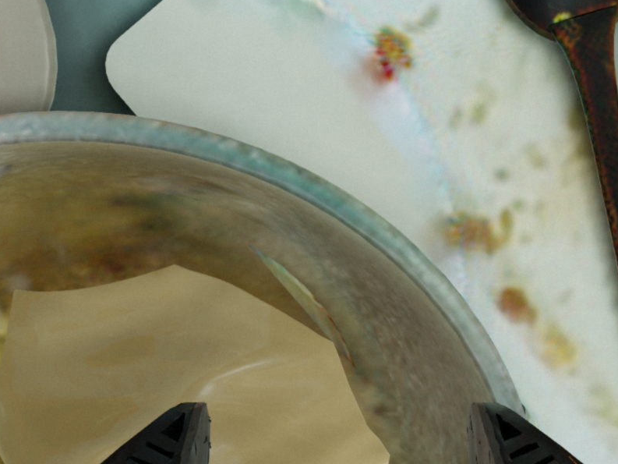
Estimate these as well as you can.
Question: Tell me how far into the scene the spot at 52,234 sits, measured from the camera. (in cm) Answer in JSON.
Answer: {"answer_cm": 22.4}

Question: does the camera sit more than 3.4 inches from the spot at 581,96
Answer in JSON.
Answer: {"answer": true}

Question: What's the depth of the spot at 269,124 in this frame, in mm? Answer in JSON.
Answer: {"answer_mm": 217}

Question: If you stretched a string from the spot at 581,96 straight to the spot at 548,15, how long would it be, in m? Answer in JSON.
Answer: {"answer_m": 0.022}

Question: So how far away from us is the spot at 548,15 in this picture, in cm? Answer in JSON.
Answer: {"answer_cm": 20.9}

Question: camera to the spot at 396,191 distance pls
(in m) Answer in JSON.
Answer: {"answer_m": 0.223}

